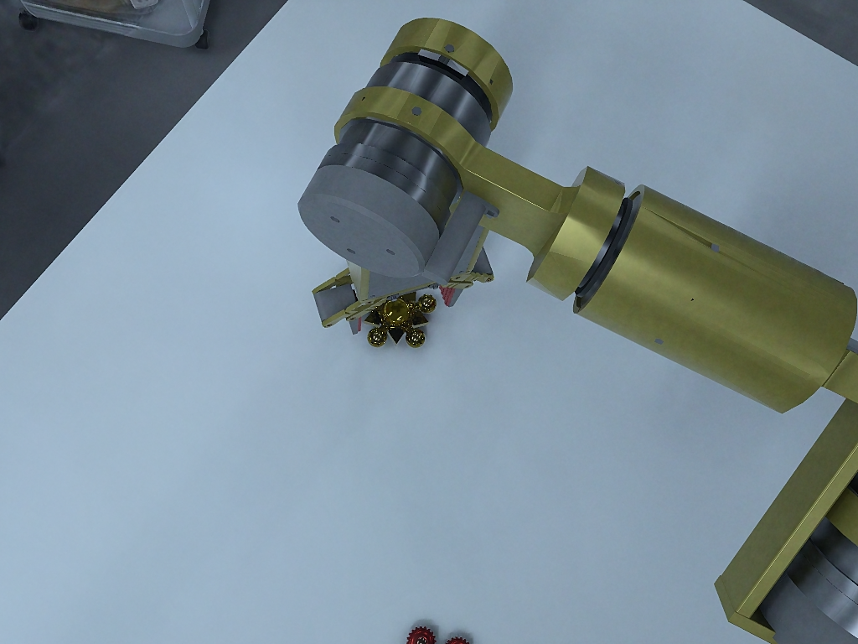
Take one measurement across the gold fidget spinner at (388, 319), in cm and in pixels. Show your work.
Actual size ≈ 5.6 cm
Opposite edges: (365, 319), (426, 319)
Size in the image = 426 - 365 = 61 px
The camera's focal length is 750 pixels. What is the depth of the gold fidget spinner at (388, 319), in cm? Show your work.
Distance from the camera = focal length * actual size / size in the image = 750 * 5.6 / 61 = 68.9 cm
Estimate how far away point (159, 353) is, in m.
0.674
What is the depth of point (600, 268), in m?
0.328
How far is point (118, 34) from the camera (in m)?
1.599
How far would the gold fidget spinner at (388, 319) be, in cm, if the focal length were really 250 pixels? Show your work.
Distance from the camera = focal length * actual size / size in the image = 250 * 5.6 / 61 = 23.0 cm
